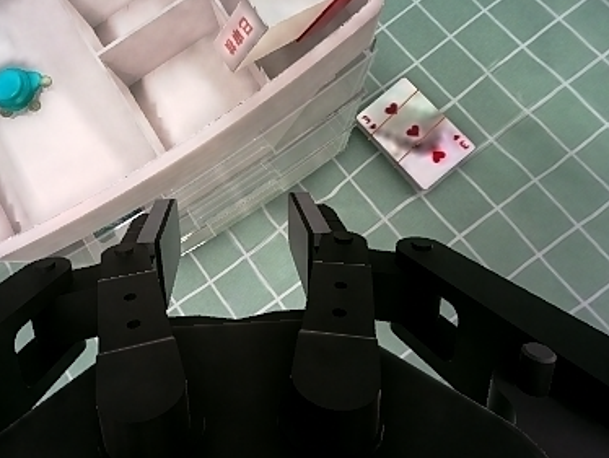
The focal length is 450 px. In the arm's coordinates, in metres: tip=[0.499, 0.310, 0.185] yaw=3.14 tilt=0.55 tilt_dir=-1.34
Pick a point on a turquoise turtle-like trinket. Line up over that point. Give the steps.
Turquoise turtle-like trinket: pixel (17, 82)
Where the gripper would land: (276, 255)
Error right in the picture ≈ -0.113 m
Error up in the picture ≈ 0.087 m
Picture right, in the arm's axes = (cos(yaw), sin(yaw)) = (cos(3.14), sin(3.14)) = (-1.000, 0.002)
Picture up, in the arm's axes = (-sin(yaw), cos(yaw)) = (-0.002, -1.000)
Move = error right · picture right + error up · picture up = -0.113 · (-1.000, 0.002) + 0.087 · (-0.002, -1.000) = (0.113, -0.087) m
New position = tip + move = (0.499, 0.310) + (0.113, -0.087) = (0.612, 0.223) m
Length of the move = √(0.113² + (-0.087)²) = 0.143 m
Lined up to begin with (within 0.02 m)? 0.143 ≥ 0.02, so no
